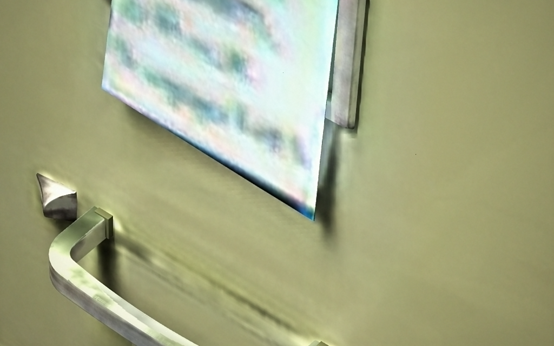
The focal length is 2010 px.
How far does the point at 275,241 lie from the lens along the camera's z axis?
1.877ft

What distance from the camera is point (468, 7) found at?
47.7cm

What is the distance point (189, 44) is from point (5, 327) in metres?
0.191

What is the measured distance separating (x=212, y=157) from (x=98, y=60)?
51 millimetres

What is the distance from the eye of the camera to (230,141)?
54.9 cm

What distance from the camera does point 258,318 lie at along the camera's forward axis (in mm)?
597

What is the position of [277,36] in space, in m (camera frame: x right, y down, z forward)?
(0.000, -0.035, 0.520)

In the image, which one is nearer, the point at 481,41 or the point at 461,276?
the point at 481,41

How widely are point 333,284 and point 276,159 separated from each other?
45 millimetres

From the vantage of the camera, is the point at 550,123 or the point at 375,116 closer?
the point at 550,123

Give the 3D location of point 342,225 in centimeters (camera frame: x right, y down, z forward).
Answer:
(1.8, 1.4, 54.9)

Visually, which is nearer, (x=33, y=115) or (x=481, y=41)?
(x=481, y=41)

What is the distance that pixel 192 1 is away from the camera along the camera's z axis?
534mm

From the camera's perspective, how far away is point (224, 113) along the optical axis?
0.546 meters

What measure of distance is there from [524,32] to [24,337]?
279 millimetres

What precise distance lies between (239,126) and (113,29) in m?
0.047

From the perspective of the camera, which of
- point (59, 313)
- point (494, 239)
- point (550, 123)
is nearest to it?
point (550, 123)

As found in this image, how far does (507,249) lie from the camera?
512 millimetres

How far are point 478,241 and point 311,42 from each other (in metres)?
0.067

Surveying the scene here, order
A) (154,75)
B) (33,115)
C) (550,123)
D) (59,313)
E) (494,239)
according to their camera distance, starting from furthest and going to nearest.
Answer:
(59,313) → (33,115) → (154,75) → (494,239) → (550,123)

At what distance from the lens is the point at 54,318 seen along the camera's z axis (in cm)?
67.2

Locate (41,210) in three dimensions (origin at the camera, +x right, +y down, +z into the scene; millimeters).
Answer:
(-75, 12, 642)

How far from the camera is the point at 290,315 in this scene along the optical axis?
58.6 centimetres
